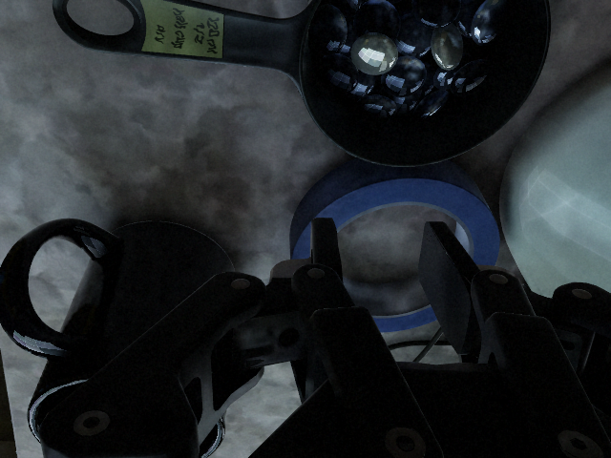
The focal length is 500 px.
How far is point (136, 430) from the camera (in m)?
0.08
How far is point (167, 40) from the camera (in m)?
0.17
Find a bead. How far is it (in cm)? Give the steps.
Position in the image: (342, 75)
Opposite edges: (321, 58), (353, 90)
Size in the image = √((353 - 321)² + (90 - 58)²) = 45 px
Physical size ≈ 1.7 cm
Depth = focal length · physical size / size in the image = 500 · 1.7 / 45 = 18.9 cm
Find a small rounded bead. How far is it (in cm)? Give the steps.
Position in the image: (383, 53)
Opposite edges: (354, 63), (394, 43)
Size in the image = √((394 - 354)² + (63 - 43)²) = 45 px
Physical size ≈ 1.7 cm
Depth = focal length · physical size / size in the image = 500 · 1.7 / 45 = 18.9 cm
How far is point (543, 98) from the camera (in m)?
0.23
